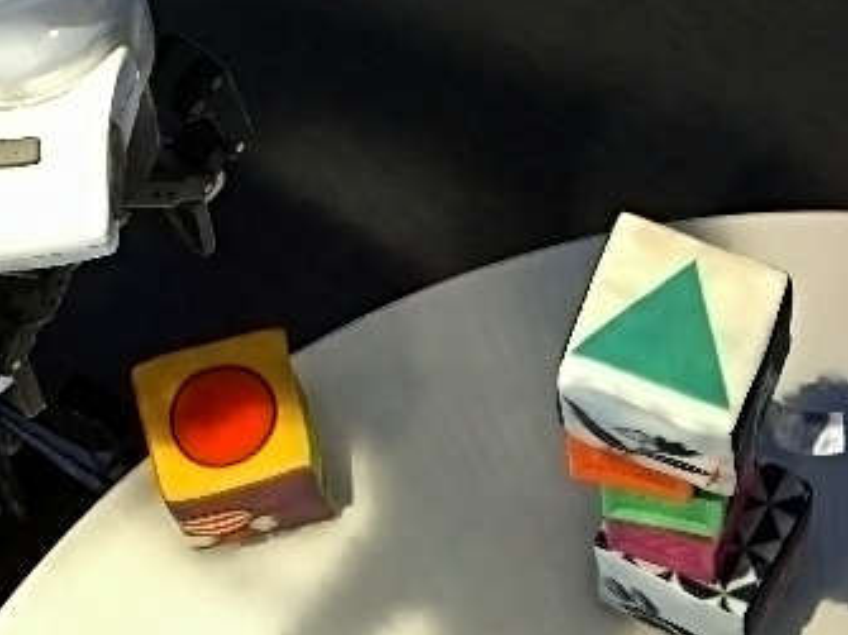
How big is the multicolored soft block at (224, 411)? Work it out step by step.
Physical span ≈ 10.1 cm
Opposite edges: (208, 344), (256, 536)
Span in the image = √((256 − 208)² + (536 − 344)²) = 198 px
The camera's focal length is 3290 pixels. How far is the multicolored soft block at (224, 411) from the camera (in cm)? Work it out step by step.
Depth = focal length × physical span ÷ span in the image = 3290 × 10.1 ÷ 198 = 167.8 cm
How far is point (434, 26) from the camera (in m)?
2.59
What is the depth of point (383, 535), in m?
1.65
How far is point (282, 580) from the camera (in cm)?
164.1
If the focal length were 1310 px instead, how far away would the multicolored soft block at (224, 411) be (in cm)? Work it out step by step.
Depth = focal length × physical span ÷ span in the image = 1310 × 10.1 ÷ 198 = 66.8 cm
